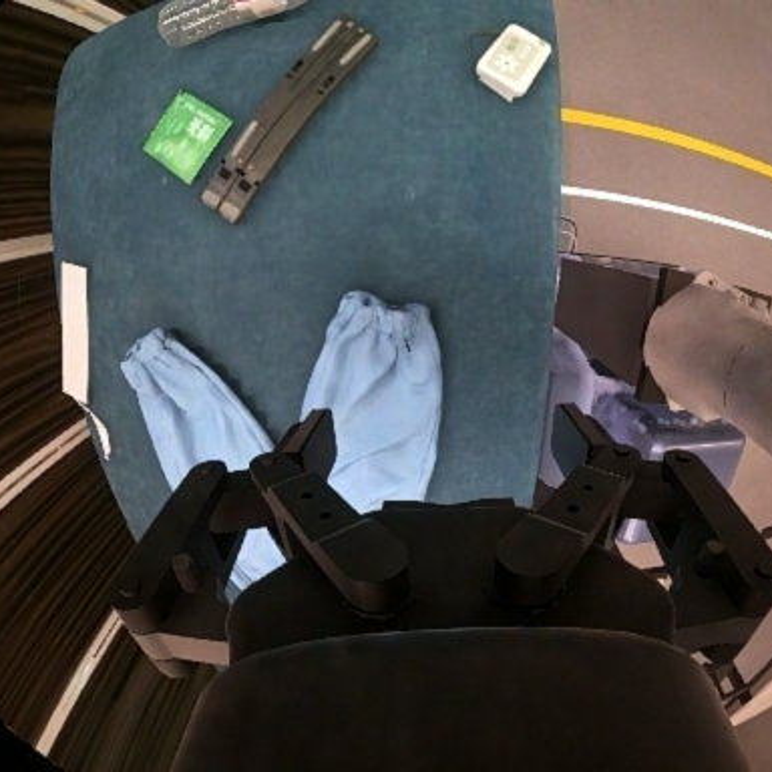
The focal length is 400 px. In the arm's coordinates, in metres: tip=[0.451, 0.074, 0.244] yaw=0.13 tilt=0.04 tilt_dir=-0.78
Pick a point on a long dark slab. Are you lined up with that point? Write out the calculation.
Long dark slab: at (344, 47)
Going straight down, the gripper lands at: (431, 303)
Offset right in the picture ~ -0.083 m
Offset up in the picture ~ 0.291 m
Picture right, in the arm's axes = (cos(yaw), sin(yaw)) = (cos(0.13), sin(0.13)) = (0.992, 0.130)
Picture up, in the arm's axes = (-sin(yaw), cos(yaw)) = (-0.130, 0.992)
Move = offset right * picture right + offset up * picture up = -0.083 * (0.992, 0.130) + 0.291 * (-0.130, 0.992) = (-0.120, 0.278) m
Goal = tip + move = (0.451, 0.074) + (-0.120, 0.278) = (0.331, 0.352) m
Distance to move = sqrt((-0.120)**2 + 0.278**2) = 0.303 m
Lined up (within 0.02 m)? 0.303 >= 0.02, so no
